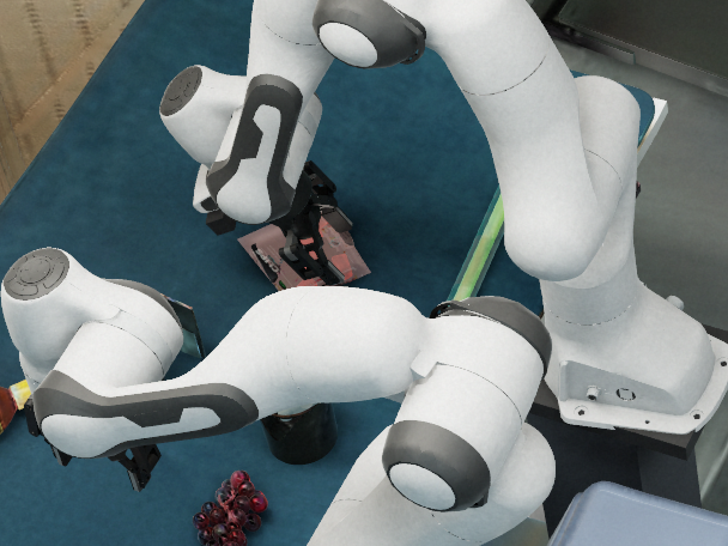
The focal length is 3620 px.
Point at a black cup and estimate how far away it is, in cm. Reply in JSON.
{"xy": [305, 447], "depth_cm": 414.9}
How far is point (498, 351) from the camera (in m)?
3.38
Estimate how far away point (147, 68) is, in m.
4.61
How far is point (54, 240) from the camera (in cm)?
444.0
